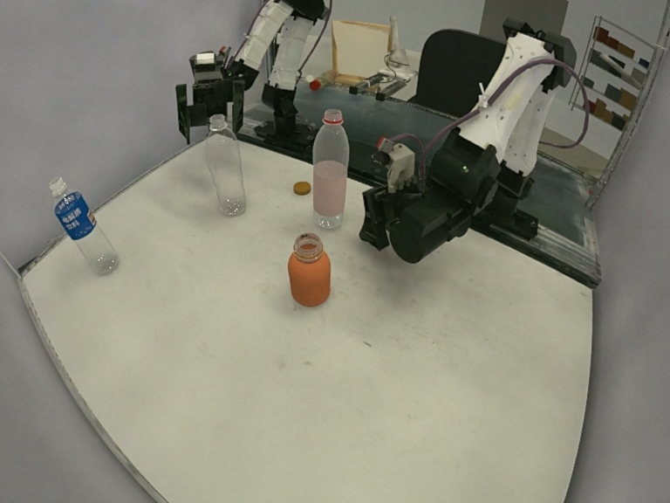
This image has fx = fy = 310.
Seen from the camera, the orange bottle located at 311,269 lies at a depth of 0.43 meters.
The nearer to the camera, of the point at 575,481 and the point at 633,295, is the point at 575,481.
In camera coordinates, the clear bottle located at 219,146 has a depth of 0.50 meters.
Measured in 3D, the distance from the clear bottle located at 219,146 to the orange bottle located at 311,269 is 0.28 meters.
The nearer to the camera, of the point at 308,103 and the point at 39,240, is the point at 39,240.
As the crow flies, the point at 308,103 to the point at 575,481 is 1.26 meters.
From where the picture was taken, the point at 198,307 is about 0.48 meters away.
